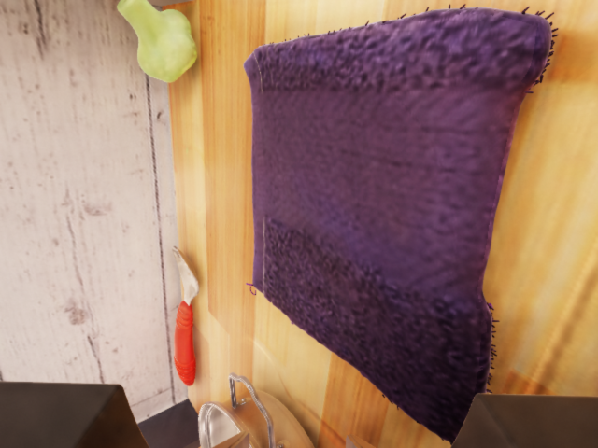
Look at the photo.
> What distance is the green toy vegetable at [166, 40] from the camera at?
A. 38.4 cm
B. 17.5 cm
C. 84.2 cm
D. 8.0 cm
B
> I'd like to know which is nearer the camera: the utensil at [182, 324] or the point at [421, 362].
A. the utensil at [182, 324]
B. the point at [421, 362]
B
> how far is it the utensil at [182, 324] to the green toy vegetable at [166, 40]
A. 34.1 cm
B. 19.3 cm
C. 10.9 cm
D. 6.2 cm
B
